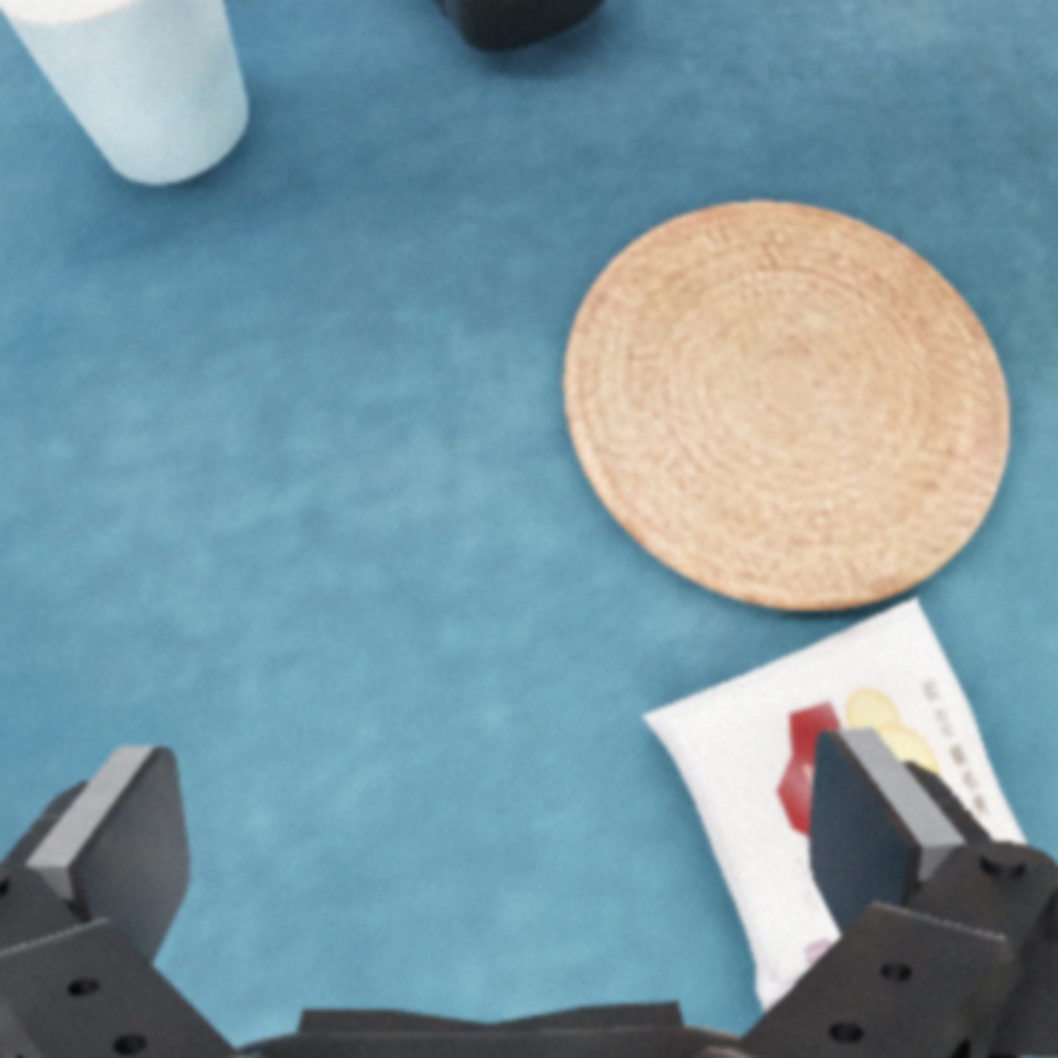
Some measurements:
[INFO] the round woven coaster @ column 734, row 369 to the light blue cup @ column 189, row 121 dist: 22.0 centimetres
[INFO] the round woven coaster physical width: 15.5 centimetres
